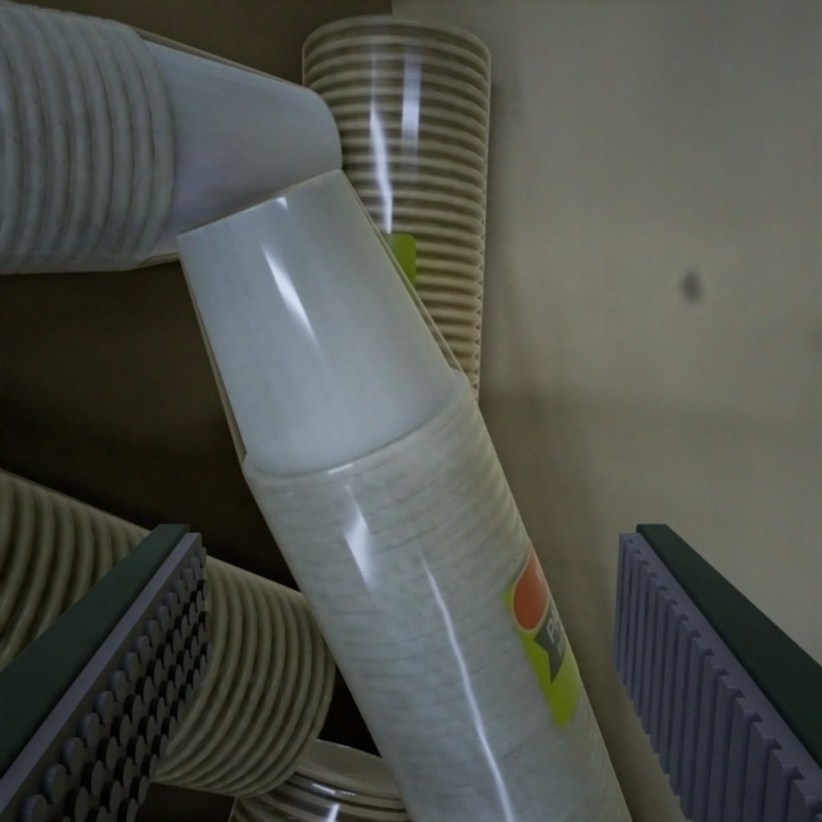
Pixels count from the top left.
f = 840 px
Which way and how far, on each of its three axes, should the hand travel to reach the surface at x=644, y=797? right: 2.8 in / down: 4.5 in / forward: 4.0 in
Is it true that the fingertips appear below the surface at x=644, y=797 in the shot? no
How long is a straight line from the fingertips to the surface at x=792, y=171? around 5.3 in
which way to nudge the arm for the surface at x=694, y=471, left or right right
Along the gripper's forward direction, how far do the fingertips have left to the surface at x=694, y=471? around 3.6 in
